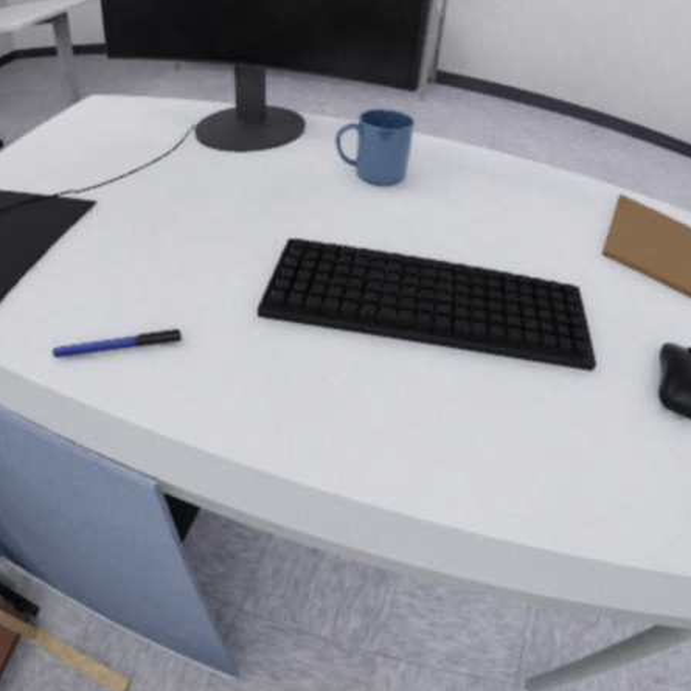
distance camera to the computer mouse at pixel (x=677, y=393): 18 in
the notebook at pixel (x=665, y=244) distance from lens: 26 in
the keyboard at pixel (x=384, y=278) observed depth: 22 in
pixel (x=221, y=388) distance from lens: 18 in
